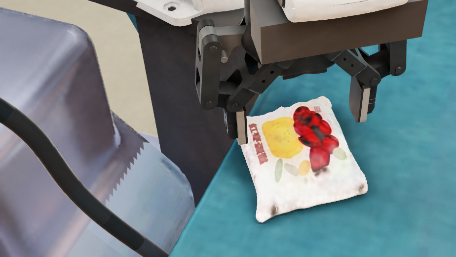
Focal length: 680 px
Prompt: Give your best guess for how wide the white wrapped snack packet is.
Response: 0.080 m

